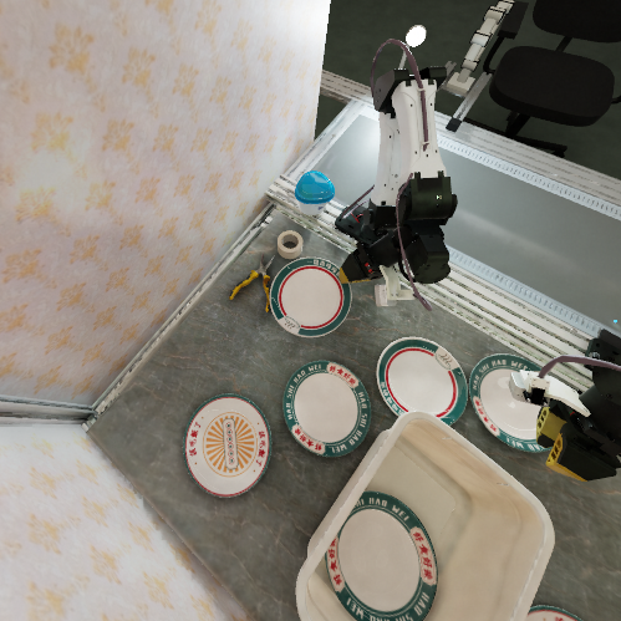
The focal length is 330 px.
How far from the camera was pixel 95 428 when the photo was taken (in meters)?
0.712

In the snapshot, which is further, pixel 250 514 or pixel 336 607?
pixel 250 514

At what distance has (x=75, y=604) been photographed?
1.281 ft

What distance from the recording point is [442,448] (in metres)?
0.669

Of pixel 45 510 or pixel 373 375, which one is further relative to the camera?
pixel 373 375

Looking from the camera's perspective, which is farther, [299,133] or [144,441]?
[299,133]

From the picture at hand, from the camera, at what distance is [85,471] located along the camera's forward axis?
1.982 feet

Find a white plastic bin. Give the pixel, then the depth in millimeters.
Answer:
(509, 548), 627 millimeters

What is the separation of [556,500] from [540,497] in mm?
27

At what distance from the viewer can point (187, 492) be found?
0.706 meters

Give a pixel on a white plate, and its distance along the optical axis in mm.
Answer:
(405,387), 805 mm

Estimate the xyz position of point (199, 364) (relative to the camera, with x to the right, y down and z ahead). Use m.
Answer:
(-0.270, 0.107, 0.775)

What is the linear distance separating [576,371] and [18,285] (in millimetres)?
1096

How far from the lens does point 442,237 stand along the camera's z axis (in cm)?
60.1

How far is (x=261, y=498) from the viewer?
721mm

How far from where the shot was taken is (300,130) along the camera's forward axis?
897 mm

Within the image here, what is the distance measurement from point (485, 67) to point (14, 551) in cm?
231.2

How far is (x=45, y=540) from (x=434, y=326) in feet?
2.583

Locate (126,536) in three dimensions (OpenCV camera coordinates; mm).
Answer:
(-302, 341, 561)
